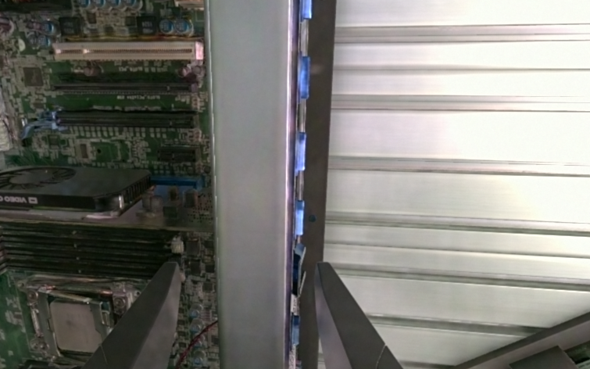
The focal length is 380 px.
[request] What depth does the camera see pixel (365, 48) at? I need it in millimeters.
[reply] 240 mm.
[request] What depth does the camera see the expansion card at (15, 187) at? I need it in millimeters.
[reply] 193 mm.
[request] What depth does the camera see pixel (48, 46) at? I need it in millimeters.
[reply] 217 mm.
